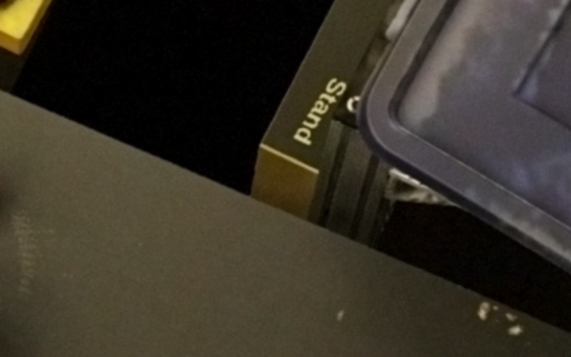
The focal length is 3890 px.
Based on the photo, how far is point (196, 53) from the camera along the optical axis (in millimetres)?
3583

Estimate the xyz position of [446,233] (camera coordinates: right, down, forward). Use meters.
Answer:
(0.148, 0.051, 3.574)

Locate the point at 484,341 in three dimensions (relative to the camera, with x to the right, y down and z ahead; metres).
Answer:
(0.141, 0.115, 2.757)

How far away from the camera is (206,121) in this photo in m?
3.560

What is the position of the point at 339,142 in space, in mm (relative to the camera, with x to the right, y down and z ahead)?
(39, -26, 2786)

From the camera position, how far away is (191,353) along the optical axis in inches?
107.79

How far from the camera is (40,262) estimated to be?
9.034ft

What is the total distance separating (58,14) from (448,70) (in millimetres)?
949

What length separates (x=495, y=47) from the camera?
2.705 metres

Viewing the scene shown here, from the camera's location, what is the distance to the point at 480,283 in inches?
140.11

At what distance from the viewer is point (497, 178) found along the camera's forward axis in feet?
8.791

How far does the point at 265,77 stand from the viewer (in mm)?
3580

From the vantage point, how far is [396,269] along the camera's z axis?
2771 millimetres
